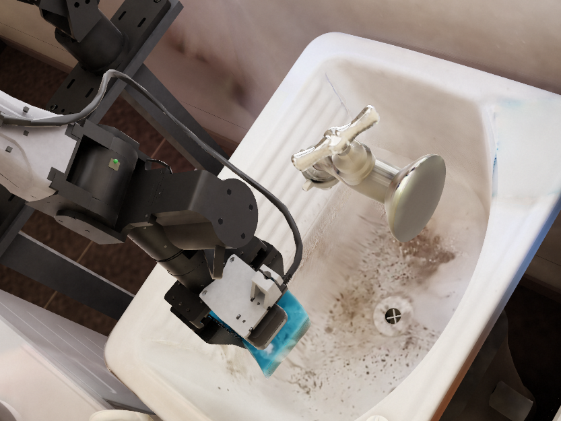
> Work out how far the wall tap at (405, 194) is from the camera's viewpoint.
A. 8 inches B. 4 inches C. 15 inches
C
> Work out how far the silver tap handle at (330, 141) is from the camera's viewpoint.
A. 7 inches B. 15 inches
B
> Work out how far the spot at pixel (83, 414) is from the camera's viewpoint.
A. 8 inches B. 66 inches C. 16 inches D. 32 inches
D
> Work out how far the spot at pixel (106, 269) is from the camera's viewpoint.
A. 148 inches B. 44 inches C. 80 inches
C
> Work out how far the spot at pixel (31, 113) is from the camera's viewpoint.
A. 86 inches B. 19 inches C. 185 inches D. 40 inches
B
